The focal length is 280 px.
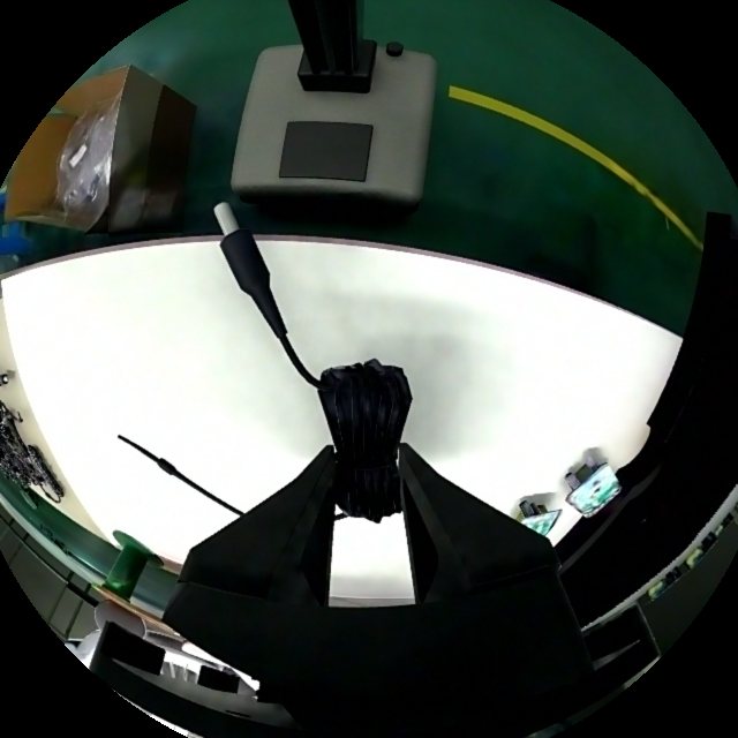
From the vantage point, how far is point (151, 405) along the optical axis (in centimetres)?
12.7

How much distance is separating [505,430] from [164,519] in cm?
27.1

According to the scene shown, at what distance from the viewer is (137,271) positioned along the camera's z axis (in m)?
0.097

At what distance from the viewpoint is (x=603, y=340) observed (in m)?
0.116

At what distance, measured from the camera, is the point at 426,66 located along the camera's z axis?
0.394 meters

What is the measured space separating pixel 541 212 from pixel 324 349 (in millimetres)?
977

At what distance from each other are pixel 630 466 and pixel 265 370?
11.17 inches

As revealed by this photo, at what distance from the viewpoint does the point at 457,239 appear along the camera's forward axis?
0.762m

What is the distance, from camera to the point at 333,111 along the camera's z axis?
17.93 inches

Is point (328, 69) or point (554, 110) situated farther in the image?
point (554, 110)

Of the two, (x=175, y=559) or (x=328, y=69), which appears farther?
(x=328, y=69)

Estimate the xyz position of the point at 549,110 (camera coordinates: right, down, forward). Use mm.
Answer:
(627, -899, 538)

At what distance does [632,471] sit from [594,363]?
0.446ft

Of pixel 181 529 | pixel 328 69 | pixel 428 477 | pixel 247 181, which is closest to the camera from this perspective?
pixel 428 477

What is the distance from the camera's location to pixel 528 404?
13.0 centimetres

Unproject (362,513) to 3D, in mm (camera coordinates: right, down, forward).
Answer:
(-3, 64, 115)

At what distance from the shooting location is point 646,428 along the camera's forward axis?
14.6 centimetres
